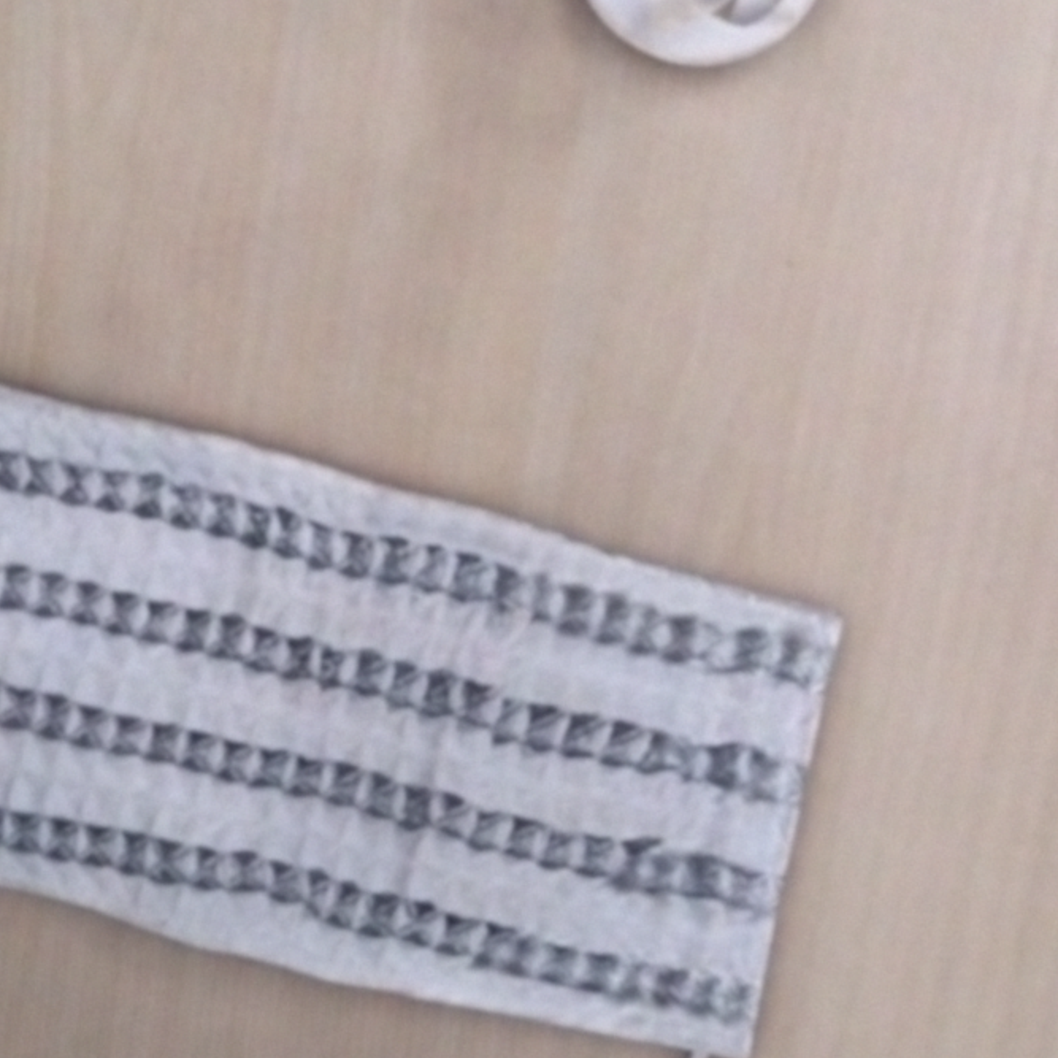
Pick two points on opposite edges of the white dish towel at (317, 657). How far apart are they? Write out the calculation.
Real size ~ 14.0 cm
Edge pixels: (231, 953), (369, 479)
Size in the image = sqrt((369 - 231)**2 + (953 - 479)**2) = 494 px
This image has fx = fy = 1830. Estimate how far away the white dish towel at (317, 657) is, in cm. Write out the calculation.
Distance from the camera = focal length * real size / size in the image = 1830 * 14.0 / 494 = 51.9 cm
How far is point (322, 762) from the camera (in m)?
0.508
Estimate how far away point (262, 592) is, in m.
0.500
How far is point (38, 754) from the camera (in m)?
0.512
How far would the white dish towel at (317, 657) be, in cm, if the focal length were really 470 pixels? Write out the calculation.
Distance from the camera = focal length * real size / size in the image = 470 * 14.0 / 494 = 13.3 cm
